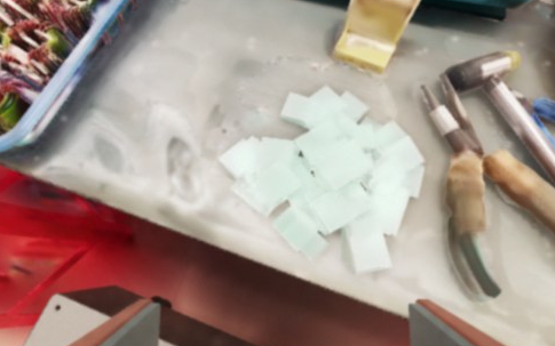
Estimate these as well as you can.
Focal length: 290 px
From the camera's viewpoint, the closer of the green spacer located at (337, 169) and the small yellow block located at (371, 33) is the green spacer.
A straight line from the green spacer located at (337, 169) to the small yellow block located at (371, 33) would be 0.135m long.
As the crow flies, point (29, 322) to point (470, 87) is 1.164m.
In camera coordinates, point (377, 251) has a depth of 0.194m.
